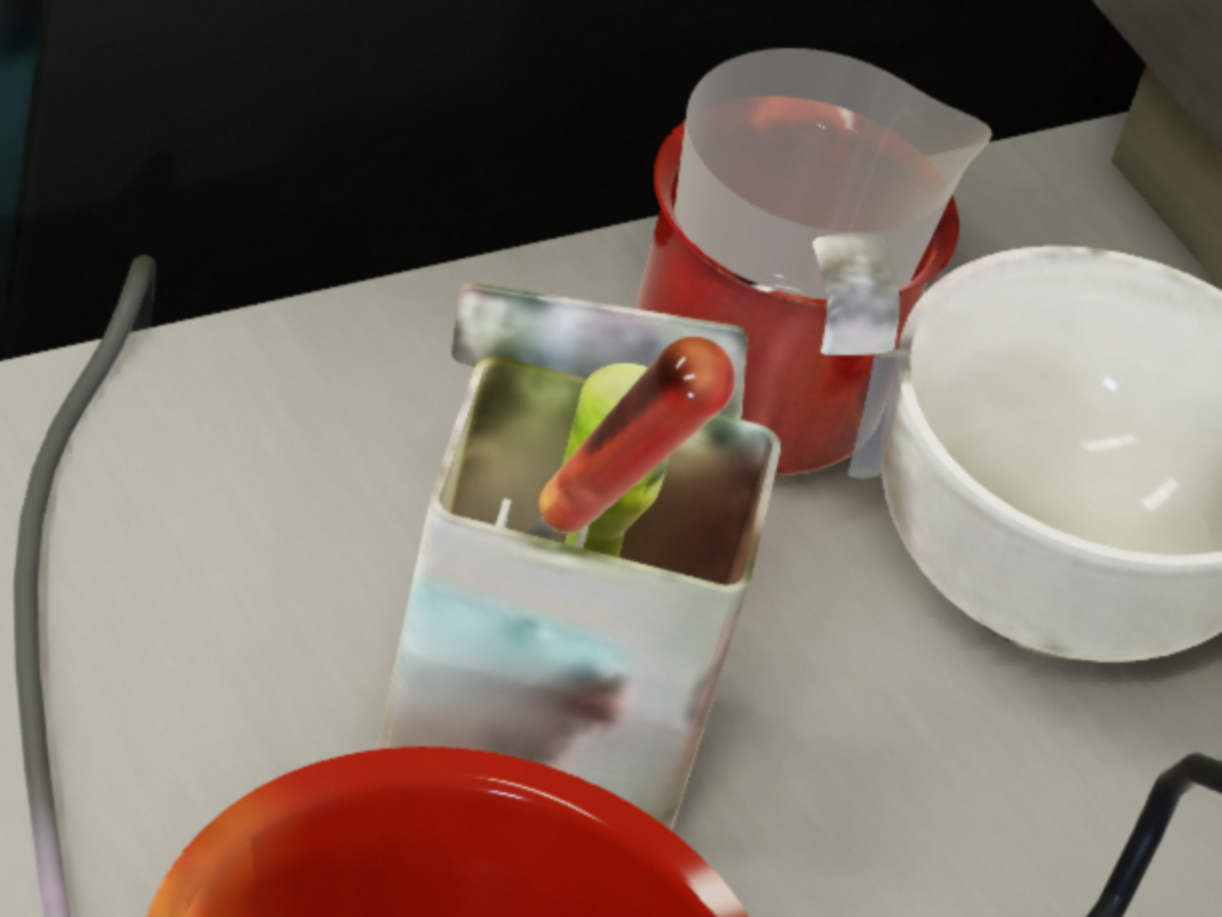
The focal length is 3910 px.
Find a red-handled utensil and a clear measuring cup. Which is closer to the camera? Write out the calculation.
Red-handled utensil: at (596, 470), depth ≈ 93.4 cm
Clear measuring cup: at (851, 177), depth ≈ 115.3 cm
Depths: 93.4 < 115.3
Answer: red-handled utensil
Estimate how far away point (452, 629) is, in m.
1.000
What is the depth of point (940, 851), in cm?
105.6
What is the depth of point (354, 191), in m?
1.261
